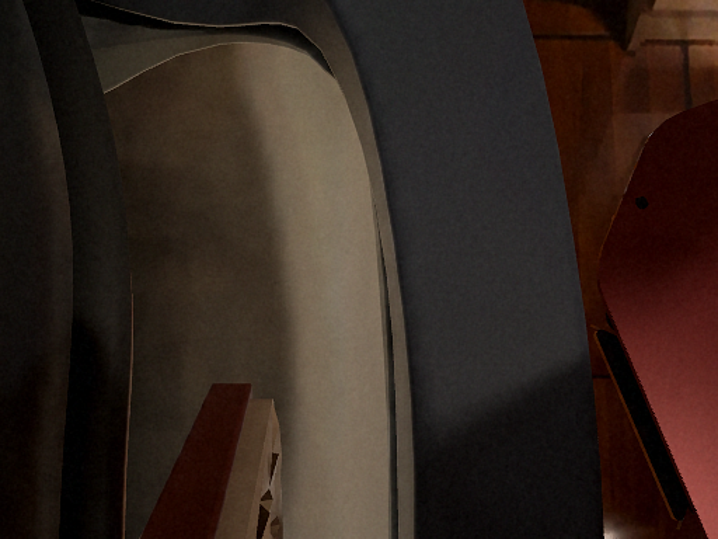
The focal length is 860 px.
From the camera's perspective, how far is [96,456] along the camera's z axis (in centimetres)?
10.6

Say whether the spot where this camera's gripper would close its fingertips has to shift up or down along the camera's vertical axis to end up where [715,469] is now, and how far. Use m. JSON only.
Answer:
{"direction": "down", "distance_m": 0.169}

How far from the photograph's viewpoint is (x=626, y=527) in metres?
1.033

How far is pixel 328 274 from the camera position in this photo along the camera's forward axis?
6.70 inches

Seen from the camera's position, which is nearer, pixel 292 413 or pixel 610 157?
pixel 292 413

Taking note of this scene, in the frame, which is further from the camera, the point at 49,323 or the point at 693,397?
the point at 693,397

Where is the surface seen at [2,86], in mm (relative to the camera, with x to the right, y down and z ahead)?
(-40, -21, 98)

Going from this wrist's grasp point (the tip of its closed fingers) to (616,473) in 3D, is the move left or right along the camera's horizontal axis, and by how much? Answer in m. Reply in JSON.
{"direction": "right", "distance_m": 0.298}

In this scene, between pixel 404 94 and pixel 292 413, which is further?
pixel 292 413

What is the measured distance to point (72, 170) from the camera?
0.374 ft

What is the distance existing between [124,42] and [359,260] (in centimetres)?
6.4

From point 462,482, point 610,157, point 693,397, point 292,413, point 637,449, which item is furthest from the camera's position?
point 610,157

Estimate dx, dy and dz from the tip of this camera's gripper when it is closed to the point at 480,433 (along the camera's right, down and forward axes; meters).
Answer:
(-0.002, -0.004, 0.011)

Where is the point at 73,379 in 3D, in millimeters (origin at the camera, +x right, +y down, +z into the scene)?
(-36, 14, 108)

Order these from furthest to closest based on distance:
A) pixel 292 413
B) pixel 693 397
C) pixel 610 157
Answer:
pixel 610 157 → pixel 693 397 → pixel 292 413

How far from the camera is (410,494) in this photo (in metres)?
0.092

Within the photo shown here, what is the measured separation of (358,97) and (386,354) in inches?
1.38

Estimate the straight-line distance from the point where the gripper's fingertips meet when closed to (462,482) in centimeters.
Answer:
1.0

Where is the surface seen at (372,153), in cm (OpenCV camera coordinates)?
(0.2, -1.4, 10.2)

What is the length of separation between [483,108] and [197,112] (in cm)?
9.5

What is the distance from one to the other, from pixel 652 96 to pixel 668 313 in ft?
1.355

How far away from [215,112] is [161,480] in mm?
74

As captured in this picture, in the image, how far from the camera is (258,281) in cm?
17.0

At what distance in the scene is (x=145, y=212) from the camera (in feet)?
0.566

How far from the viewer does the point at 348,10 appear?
0.098 metres

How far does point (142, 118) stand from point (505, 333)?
11.1 centimetres

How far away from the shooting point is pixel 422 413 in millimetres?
89
